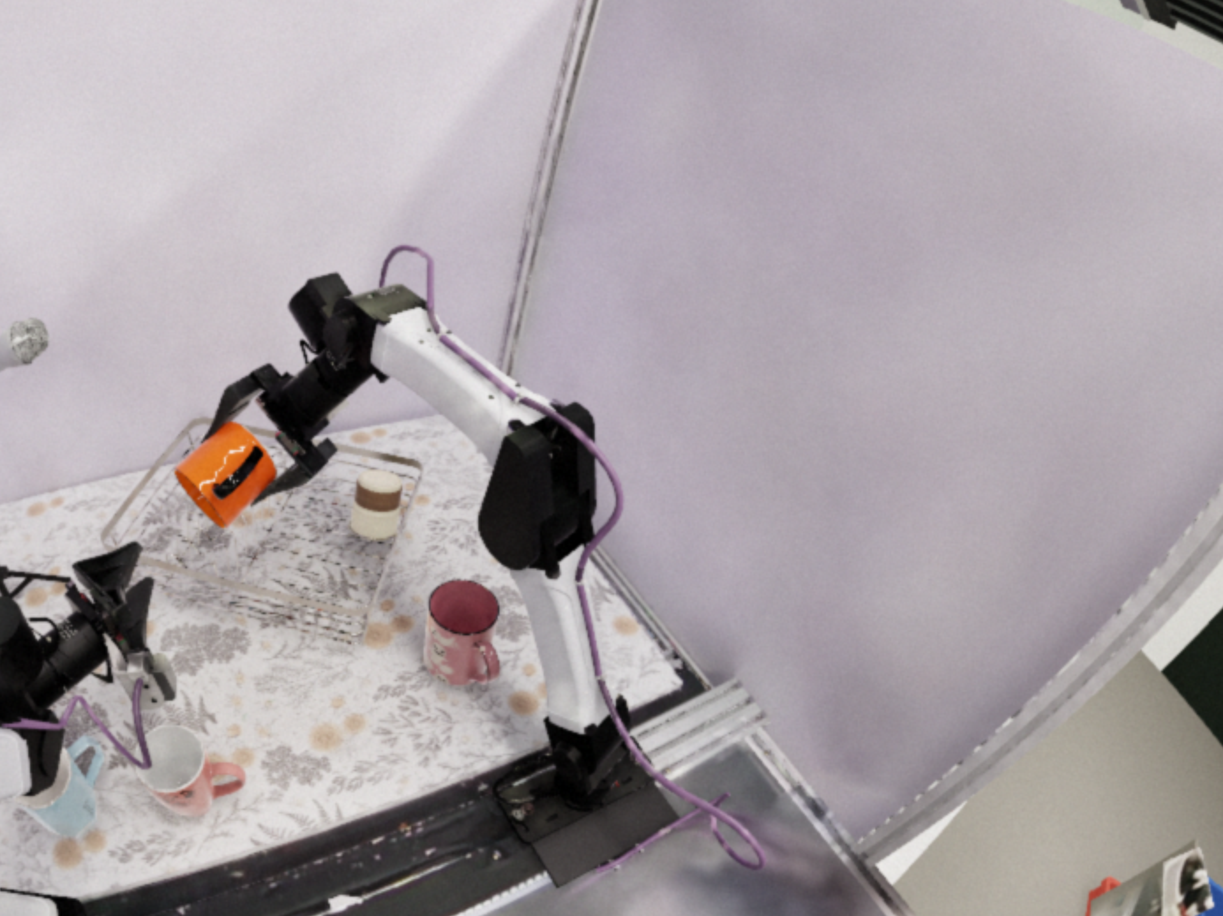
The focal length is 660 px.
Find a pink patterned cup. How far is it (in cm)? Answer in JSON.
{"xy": [450, 634], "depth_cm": 76.3}
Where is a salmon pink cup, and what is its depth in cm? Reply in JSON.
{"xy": [179, 777], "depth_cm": 63.2}
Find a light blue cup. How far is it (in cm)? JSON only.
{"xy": [76, 814], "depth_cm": 51.2}
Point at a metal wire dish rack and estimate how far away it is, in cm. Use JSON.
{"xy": [230, 585], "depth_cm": 73.7}
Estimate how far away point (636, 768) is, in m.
0.792
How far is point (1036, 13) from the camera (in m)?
0.373
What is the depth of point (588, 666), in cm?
62.9
